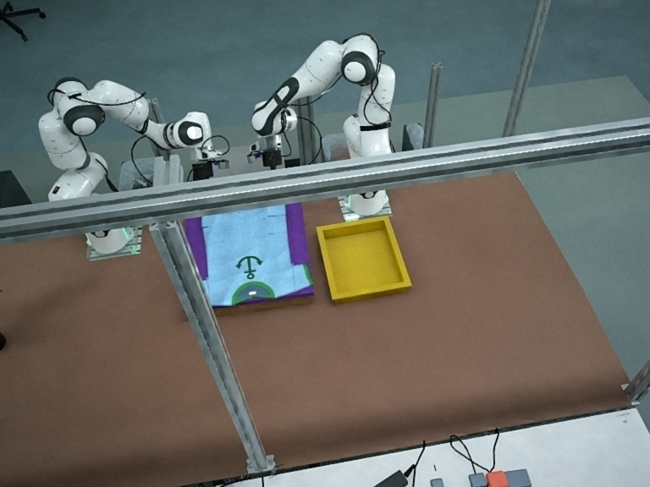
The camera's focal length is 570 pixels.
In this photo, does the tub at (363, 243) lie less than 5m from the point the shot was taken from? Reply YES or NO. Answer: YES.
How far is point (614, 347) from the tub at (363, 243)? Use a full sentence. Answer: The real-world distance between point (614, 347) and the tub at (363, 243) is approximately 1.42m.
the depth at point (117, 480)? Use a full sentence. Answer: From the lens, point (117, 480) is about 1.72m away.
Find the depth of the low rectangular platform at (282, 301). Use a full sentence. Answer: In camera coordinates, the low rectangular platform at (282, 301) has a depth of 2.05m.
